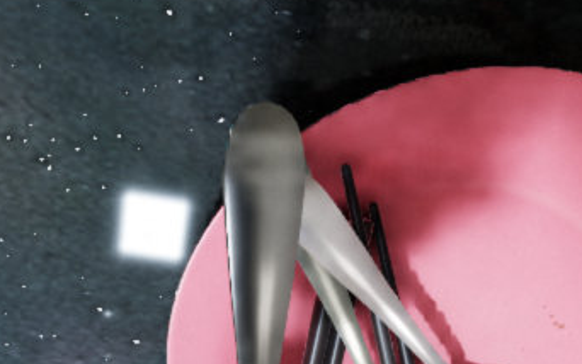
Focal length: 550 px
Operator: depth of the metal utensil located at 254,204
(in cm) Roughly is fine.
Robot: 12 cm.
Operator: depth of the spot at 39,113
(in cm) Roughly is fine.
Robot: 19 cm.
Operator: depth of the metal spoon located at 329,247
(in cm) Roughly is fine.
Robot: 18 cm.
